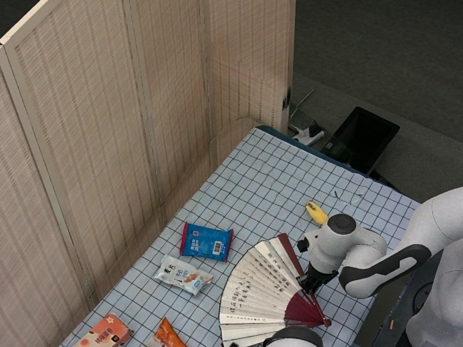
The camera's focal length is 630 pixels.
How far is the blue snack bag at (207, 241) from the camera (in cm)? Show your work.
Real size ≈ 16.5 cm
Opposite edges: (182, 238), (230, 245)
Size in pixels = √((230 − 182)² + (245 − 238)²) = 49 px
Depth = focal length × real size / size in pixels = 630 × 16.5 / 49 = 212.1 cm
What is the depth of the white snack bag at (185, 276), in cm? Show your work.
Real size ≈ 16.0 cm
Opposite edges: (161, 265), (206, 286)
Size in pixels = √((206 − 161)² + (286 − 265)²) = 50 px
Depth = focal length × real size / size in pixels = 630 × 16.0 / 50 = 201.6 cm
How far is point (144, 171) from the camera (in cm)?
223.6
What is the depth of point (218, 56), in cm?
250.6
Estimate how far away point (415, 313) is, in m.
1.96
